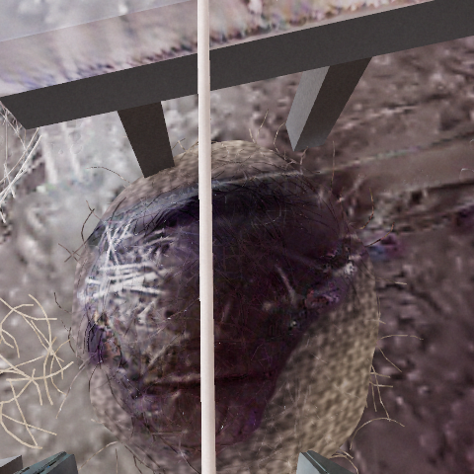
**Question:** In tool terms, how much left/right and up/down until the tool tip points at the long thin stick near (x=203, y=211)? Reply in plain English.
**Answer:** 0.1 inches to the right and 0.9 inches up, roughly.

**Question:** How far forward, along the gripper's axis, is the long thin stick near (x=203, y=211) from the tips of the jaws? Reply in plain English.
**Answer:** 2.4 inches or so.

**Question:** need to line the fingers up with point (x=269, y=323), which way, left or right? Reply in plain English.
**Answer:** Going by the photo, right.

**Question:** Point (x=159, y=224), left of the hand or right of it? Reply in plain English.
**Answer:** It's left for point (x=159, y=224).

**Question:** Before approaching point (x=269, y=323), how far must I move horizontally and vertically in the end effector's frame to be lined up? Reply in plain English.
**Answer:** To center point (x=269, y=323) on the tool axis, the gripper moves 2.5 inches to the right and 8.2 inches down.

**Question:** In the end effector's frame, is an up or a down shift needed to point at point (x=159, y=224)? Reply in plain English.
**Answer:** In gripper coordinates, pointing straight at point (x=159, y=224) requires the gripper to move down.

